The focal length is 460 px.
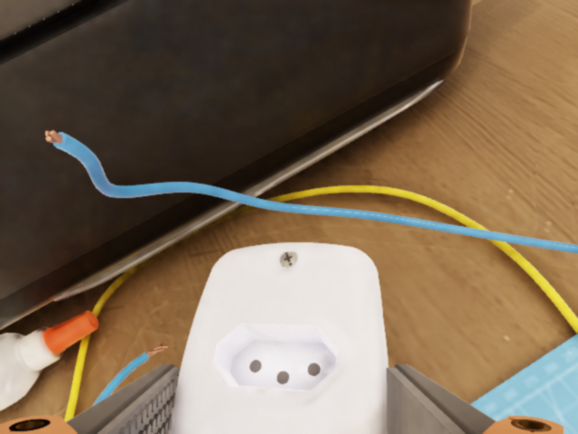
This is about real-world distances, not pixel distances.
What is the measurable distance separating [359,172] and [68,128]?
15.8 centimetres

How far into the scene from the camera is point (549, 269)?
0.695 ft

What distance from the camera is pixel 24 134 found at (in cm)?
17.5

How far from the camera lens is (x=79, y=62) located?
16.6cm

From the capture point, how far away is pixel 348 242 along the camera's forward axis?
246 mm

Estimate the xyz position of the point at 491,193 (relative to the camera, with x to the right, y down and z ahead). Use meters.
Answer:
(0.107, -0.013, 0.242)

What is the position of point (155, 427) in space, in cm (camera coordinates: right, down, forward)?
(-3.5, 5.5, 11.9)

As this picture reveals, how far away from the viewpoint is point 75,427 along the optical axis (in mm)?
88

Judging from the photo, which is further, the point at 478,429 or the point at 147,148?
the point at 147,148

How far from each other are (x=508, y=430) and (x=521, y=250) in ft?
0.55

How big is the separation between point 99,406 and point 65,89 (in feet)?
0.40

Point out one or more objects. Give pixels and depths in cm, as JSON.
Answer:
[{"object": "yellow wire", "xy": [469, 222], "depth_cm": 22.9}, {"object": "blue wire", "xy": [151, 189], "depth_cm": 15.2}]

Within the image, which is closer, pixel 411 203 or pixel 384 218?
pixel 384 218

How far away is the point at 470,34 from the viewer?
31.7cm

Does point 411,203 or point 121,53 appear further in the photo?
point 411,203

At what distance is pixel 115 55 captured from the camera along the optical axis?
170 millimetres

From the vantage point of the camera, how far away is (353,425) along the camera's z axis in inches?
4.65

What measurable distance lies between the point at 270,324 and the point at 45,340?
6.16 inches
